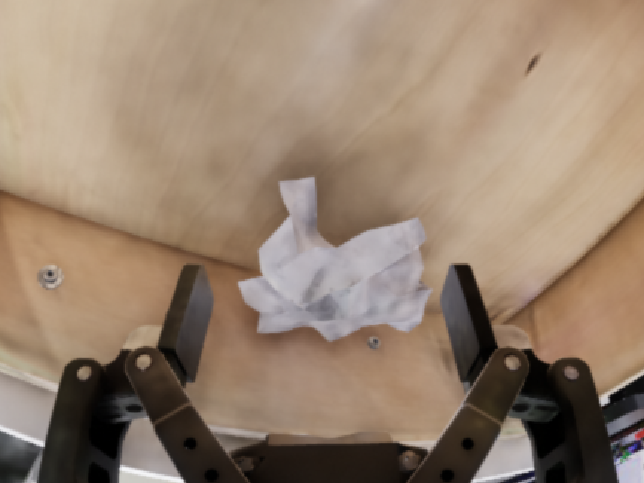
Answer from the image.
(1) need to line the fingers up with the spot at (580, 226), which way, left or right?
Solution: right
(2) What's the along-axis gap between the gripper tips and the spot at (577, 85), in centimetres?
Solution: about 2.8 cm
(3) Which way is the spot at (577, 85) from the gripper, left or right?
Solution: right
